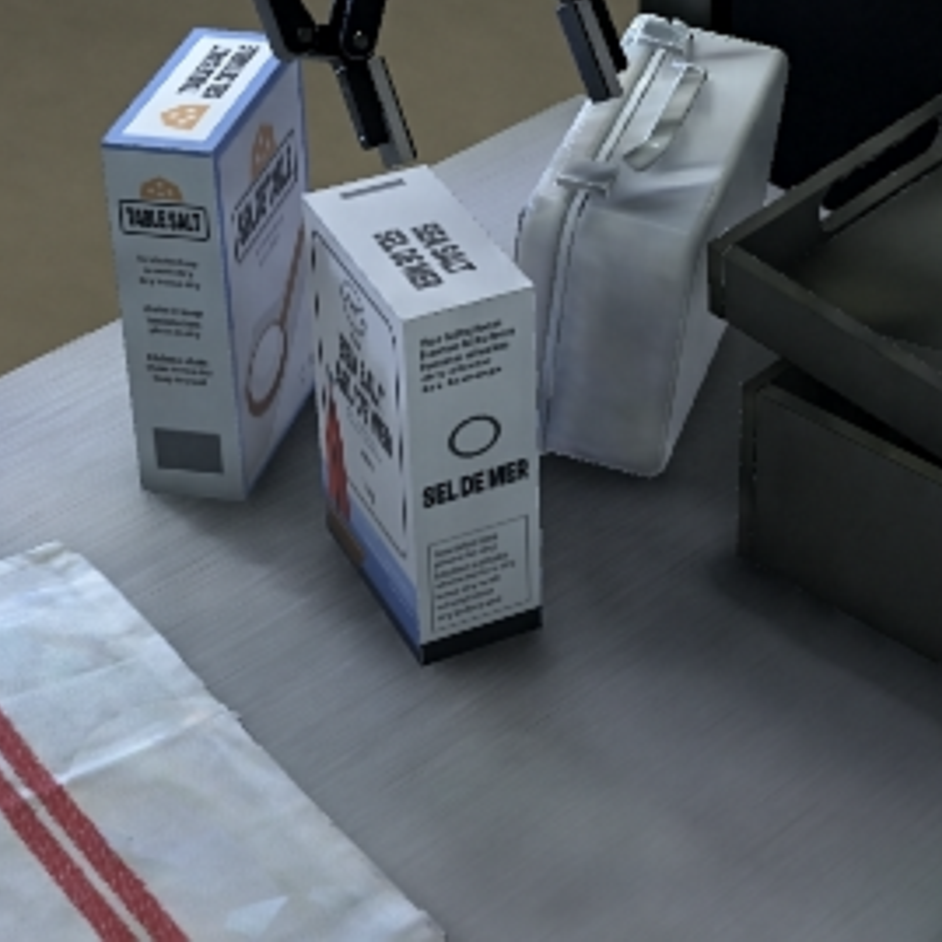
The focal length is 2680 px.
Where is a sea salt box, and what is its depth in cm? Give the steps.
Location: (439, 404)
Endpoints: (412, 168), (449, 657)
Size in the image = √((449 − 412)² + (657 − 168)²) = 490 px
Physical size ≈ 18.8 cm
Depth = focal length × physical size / size in the image = 2680 × 18.8 / 490 = 102.8 cm
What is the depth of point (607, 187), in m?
1.082
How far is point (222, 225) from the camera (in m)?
1.046
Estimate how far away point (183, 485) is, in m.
1.116
